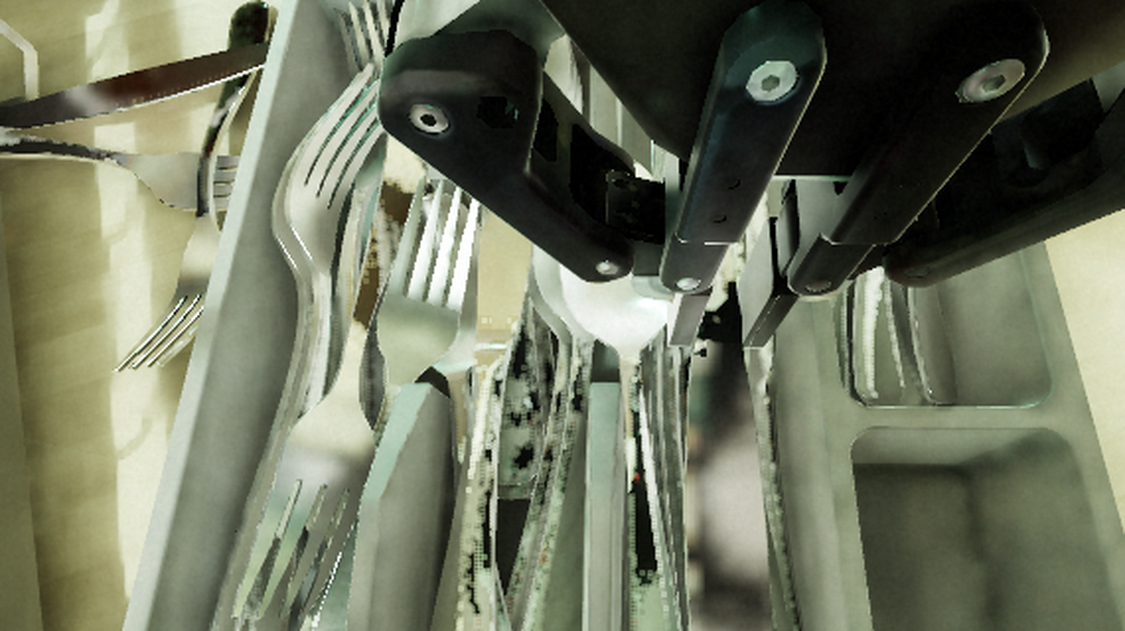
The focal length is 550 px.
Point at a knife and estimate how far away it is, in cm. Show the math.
Position in the image: (723, 592)
Opposite edges: (685, 572), (769, 566)
Size in pixels = sqrt((769 - 685)**2 + (572 - 566)**2) = 84 px
True size ~ 2.1 cm
Depth = focal length * true size / size in pixels = 550 * 2.1 / 84 = 13.8 cm
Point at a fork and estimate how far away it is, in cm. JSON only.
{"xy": [182, 322], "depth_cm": 20.3}
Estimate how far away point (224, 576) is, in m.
0.163
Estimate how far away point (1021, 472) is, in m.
0.165
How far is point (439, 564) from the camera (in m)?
0.183
